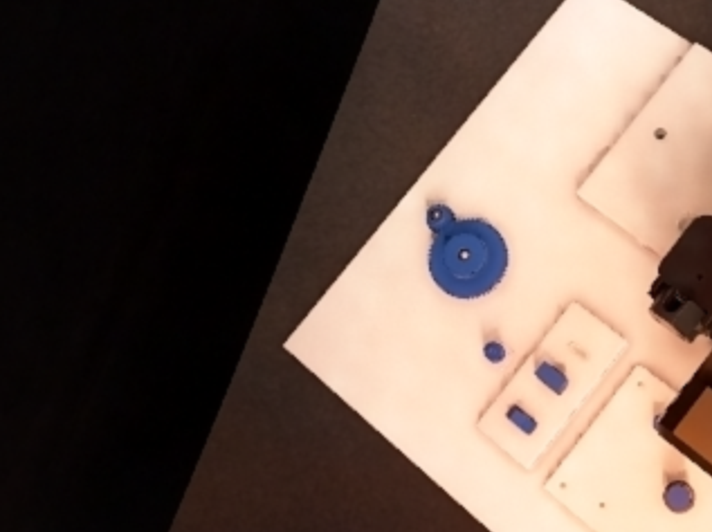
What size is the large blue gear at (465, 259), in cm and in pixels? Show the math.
Physical span ≈ 6.3 cm
Edge pixels: (431, 277), (505, 240)
Span in pixels = √((505 − 431)² + (277 − 240)²) = 83 px
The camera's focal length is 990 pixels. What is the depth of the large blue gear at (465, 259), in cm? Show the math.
Distance = focal length × physical span / span in pixels = 990 × 6.3 / 83 = 75.1 cm
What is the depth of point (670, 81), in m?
0.754
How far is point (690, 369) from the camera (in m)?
0.708
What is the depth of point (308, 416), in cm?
76.1
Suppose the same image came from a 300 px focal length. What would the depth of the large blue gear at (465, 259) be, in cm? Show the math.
Distance = focal length × physical span / span in pixels = 300 × 6.3 / 83 = 22.8 cm
